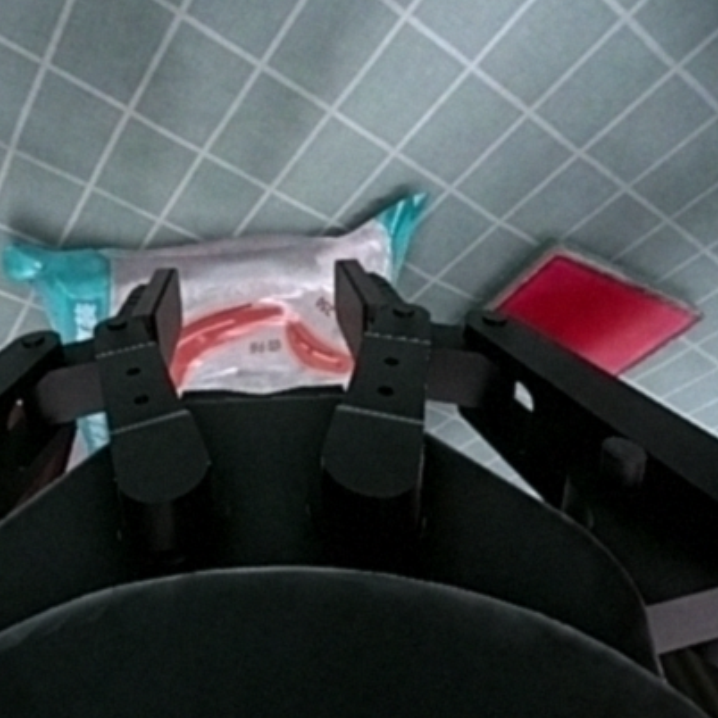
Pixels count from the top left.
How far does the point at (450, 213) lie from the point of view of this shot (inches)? 10.0
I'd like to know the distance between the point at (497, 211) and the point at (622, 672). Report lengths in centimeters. 24.9
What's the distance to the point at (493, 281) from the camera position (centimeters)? 30.0
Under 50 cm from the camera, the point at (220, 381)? yep
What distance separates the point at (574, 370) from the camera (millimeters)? 103
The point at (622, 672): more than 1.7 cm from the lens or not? yep
